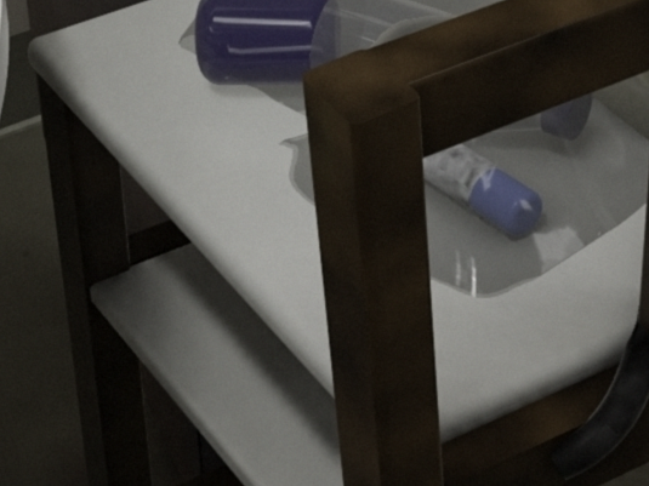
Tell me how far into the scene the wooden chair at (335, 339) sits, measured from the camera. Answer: 94.6 cm.
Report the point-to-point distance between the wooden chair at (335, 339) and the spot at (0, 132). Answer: 128.1 cm.
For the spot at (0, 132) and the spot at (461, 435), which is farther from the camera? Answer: The spot at (0, 132).
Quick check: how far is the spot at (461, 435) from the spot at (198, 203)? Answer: 20.2 cm.
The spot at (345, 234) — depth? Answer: 89.1 cm.
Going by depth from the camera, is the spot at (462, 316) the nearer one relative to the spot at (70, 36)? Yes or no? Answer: Yes.
